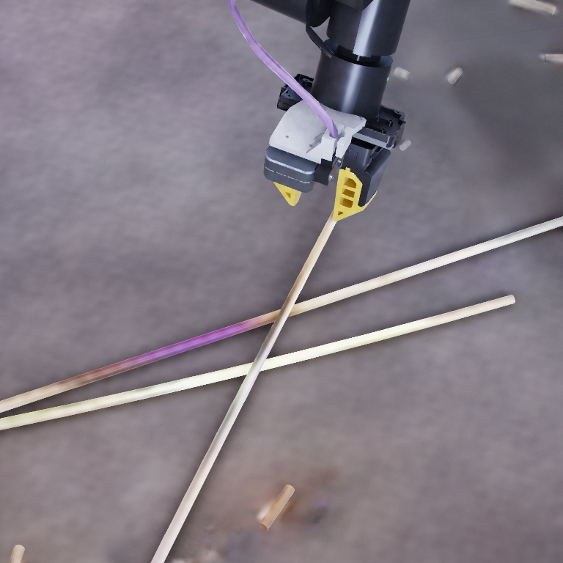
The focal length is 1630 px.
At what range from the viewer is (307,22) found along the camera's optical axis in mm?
1275

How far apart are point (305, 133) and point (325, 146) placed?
0.111ft

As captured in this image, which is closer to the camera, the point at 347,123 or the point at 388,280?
the point at 347,123

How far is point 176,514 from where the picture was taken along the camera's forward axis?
120.5 centimetres

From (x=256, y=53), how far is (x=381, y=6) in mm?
109

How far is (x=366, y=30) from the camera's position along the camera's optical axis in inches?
48.94

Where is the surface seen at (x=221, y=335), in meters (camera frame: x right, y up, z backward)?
(-0.049, -0.044, -1.325)

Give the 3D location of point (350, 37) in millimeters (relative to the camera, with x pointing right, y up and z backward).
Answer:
(53, 187, -1248)

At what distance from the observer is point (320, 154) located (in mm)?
1221

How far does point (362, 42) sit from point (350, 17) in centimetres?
2.2

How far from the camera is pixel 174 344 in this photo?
4.327 ft

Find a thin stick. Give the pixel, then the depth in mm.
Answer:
(163, 554), 1182 mm

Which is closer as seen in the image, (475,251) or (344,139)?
(344,139)

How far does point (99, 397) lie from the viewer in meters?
1.28

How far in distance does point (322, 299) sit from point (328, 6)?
24.1 cm

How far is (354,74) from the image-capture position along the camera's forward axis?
126.0 centimetres

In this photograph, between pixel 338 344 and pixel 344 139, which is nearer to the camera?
pixel 344 139

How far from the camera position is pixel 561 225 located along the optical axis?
1408mm
